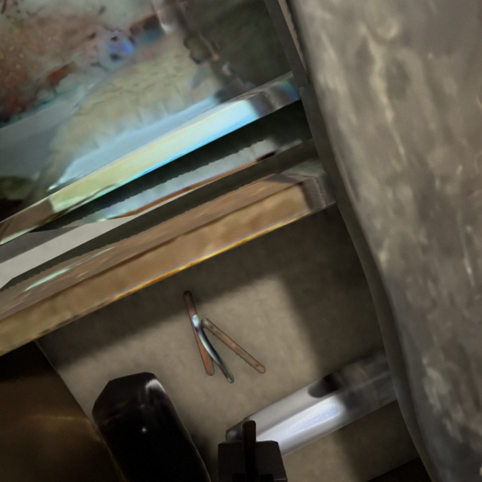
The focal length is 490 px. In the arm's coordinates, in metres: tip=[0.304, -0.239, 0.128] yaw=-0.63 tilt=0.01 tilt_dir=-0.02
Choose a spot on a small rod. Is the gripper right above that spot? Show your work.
Small rod: pixel (227, 370)
Where the gripper would land: (228, 323)
Gap right in the image ≈ -0.002 m
Gap up in the image ≈ -0.026 m
Image right, in the arm's axes = (cos(yaw), sin(yaw)) = (cos(-0.63), sin(-0.63)) = (0.808, -0.589)
Image up, in the arm's axes = (-sin(yaw), cos(yaw)) = (0.589, 0.808)
Move = gap right × image right + gap up × image up = -0.002 × (0.808, -0.589) + (-0.026) × (0.589, 0.808) = (-0.017, -0.020) m
New position = tip + move = (0.304, -0.239) + (-0.017, -0.020) = (0.287, -0.259) m
Distance to move = √((-0.017)² + (-0.020)²) = 0.026 m
Lined up (within 0.02 m)? 0.026 ≥ 0.02, so no
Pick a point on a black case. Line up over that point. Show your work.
Black case: pixel (147, 412)
Where the gripper would land: (228, 323)
Gap right in the image ≈ -0.045 m
Gap up in the image ≈ -0.037 m
Image right, in the arm's axes = (cos(yaw), sin(yaw)) = (cos(-0.63), sin(-0.63)) = (0.808, -0.589)
Image up, in the arm's axes = (-sin(yaw), cos(yaw)) = (0.589, 0.808)
Move = gap right × image right + gap up × image up = -0.045 × (0.808, -0.589) + (-0.037) × (0.589, 0.808) = (-0.058, -0.003) m
New position = tip + move = (0.304, -0.239) + (-0.058, -0.003) = (0.246, -0.242) m
Distance to move = √((-0.058)² + (-0.003)²) = 0.058 m
Lined up before the move (within 0.02 m)? 0.058 ≥ 0.02, so no
